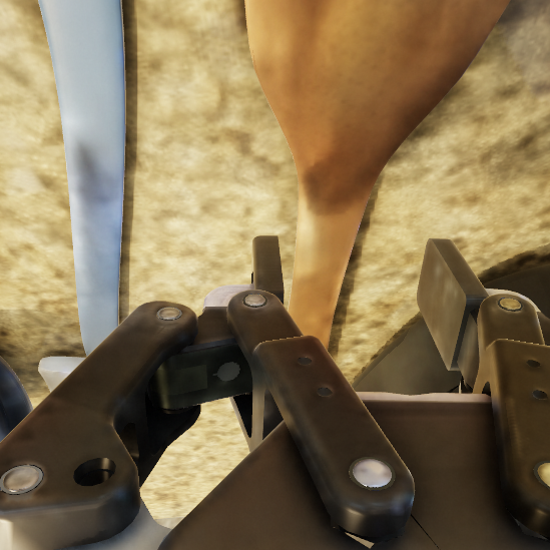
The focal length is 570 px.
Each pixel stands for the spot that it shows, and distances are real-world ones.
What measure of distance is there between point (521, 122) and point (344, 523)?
0.147 m

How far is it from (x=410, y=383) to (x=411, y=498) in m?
0.171

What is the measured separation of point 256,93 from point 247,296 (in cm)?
6.8

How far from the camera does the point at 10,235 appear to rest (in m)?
0.204

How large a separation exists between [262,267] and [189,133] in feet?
0.179

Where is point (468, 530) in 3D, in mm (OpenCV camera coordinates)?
(26, 35, 76)

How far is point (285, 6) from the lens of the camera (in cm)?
13.2

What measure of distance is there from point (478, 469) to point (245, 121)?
0.121 meters

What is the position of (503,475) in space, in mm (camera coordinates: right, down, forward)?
(33, 29, 81)

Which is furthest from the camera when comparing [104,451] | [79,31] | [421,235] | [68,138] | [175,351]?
[421,235]

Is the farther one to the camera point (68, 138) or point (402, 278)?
point (402, 278)

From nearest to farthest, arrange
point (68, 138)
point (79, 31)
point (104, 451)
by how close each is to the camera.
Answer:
point (104, 451) → point (79, 31) → point (68, 138)

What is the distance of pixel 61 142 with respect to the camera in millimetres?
174

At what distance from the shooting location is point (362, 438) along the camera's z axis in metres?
0.081

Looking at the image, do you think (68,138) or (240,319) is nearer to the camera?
(240,319)

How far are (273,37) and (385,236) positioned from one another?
9.7cm

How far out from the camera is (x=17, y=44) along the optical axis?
150 mm

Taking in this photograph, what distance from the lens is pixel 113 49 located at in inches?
5.75

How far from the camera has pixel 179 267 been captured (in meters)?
0.223

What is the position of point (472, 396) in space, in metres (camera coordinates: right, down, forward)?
(0.036, 0.022, 0.103)

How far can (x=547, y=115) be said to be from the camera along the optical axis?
6.97 inches

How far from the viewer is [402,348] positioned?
0.248 meters
